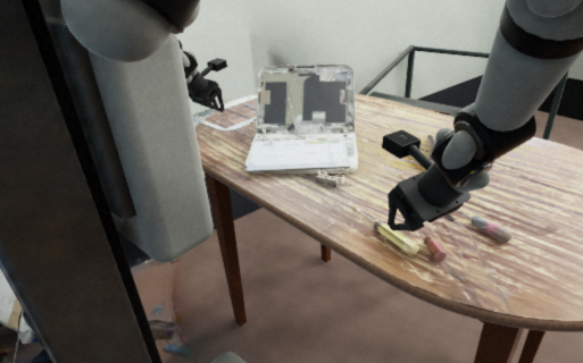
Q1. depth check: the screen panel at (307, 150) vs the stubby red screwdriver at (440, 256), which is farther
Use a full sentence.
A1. Comparing the screen panel at (307, 150) with the stubby red screwdriver at (440, 256), the object at greater depth is the screen panel.

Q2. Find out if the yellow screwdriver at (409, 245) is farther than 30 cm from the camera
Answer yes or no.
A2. Yes

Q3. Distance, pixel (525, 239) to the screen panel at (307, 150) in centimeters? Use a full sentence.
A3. As the crow flies, pixel (525, 239) to the screen panel at (307, 150) is 50.1 cm.

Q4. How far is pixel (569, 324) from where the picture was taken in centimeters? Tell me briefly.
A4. Pixel (569, 324) has a depth from the camera of 52.2 cm.

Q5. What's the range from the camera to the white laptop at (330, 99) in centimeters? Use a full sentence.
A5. Along the camera's viewing axis, the white laptop at (330, 99) is 105.8 cm out.

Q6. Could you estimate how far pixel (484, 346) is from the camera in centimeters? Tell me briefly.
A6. The z-distance from the camera to pixel (484, 346) is 64.5 cm.

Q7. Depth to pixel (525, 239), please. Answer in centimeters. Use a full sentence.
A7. The distance from the camera to pixel (525, 239) comes out to 66.9 cm.

